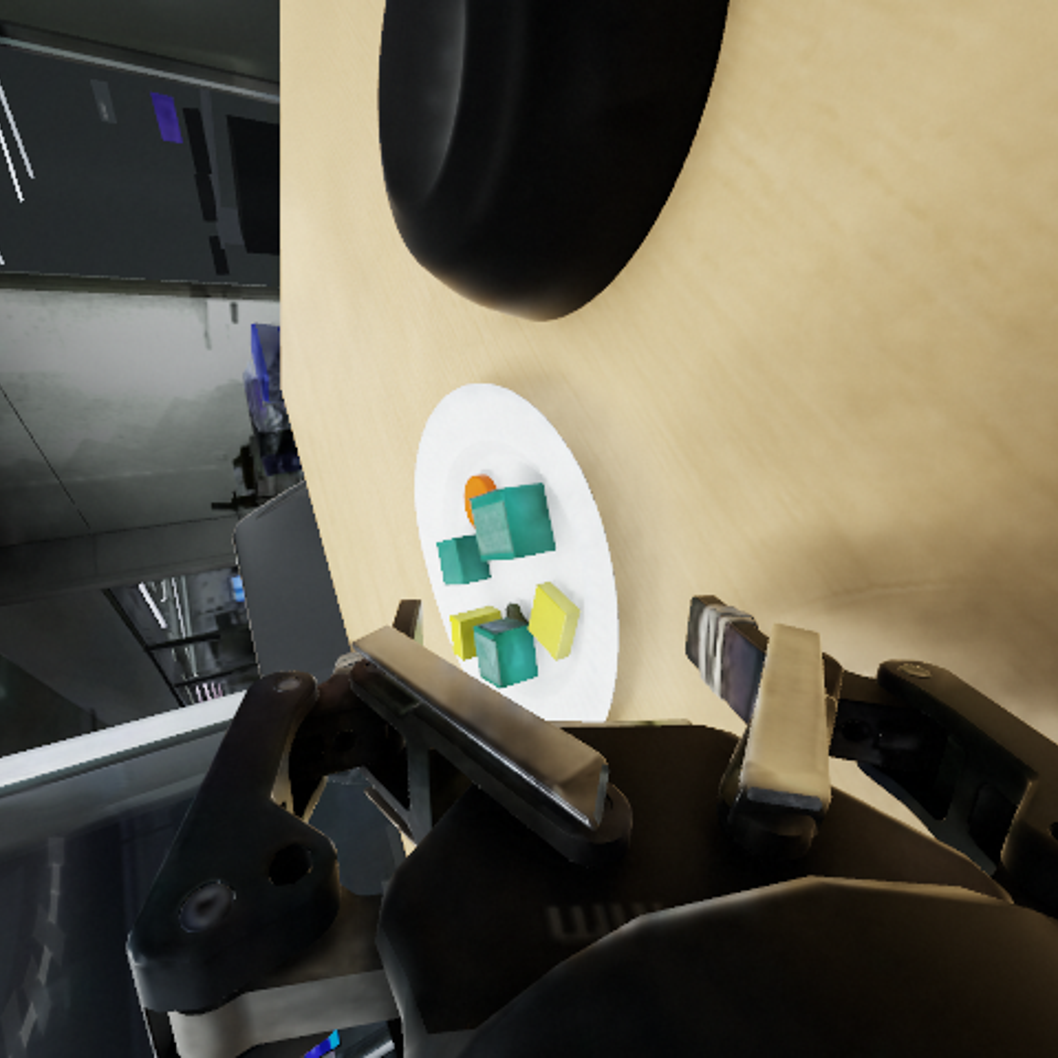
- width of the green block at pixel (x=505, y=525) in scene: 4.3cm
- line length the green block at pixel (x=505, y=525) to the yellow block at pixel (x=549, y=613): 5.3cm
- depth of the yellow block at pixel (x=549, y=613): 26.3cm
